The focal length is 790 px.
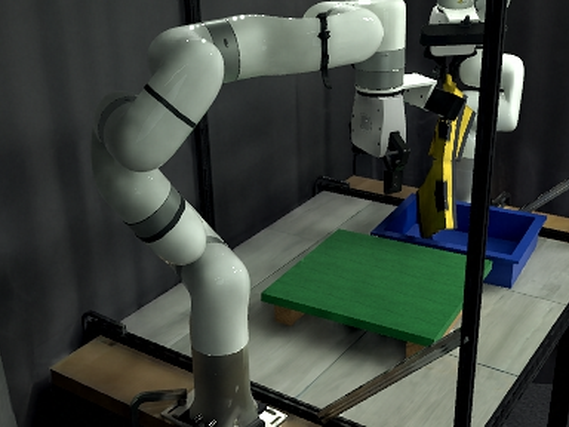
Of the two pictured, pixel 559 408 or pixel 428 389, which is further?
pixel 559 408

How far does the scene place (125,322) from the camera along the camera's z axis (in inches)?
65.77

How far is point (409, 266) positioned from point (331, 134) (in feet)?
2.538

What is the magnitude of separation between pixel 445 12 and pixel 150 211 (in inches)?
33.66

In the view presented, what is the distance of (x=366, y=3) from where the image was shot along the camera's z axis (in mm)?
1196

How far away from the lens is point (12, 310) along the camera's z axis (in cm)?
144.6

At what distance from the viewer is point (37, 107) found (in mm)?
1430

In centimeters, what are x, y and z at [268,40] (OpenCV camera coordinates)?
(-2.2, -24.2, 110.8)

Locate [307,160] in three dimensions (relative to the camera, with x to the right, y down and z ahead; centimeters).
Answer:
(6.8, -15.5, 233.8)

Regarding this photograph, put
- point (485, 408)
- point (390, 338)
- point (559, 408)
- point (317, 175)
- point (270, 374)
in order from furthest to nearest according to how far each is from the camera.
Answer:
point (317, 175) > point (559, 408) > point (390, 338) > point (270, 374) > point (485, 408)

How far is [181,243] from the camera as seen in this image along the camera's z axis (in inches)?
45.94

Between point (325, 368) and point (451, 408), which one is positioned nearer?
point (451, 408)

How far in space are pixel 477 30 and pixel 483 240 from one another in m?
0.693

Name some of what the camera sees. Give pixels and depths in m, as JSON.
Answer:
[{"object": "board", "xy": [335, 277], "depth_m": 1.682}, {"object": "shorts", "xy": [434, 218], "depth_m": 1.862}]

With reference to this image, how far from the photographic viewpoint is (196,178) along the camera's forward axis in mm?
1989

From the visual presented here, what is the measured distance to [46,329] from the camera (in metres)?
1.560

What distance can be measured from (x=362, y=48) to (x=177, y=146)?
305 millimetres

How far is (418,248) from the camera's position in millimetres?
1805
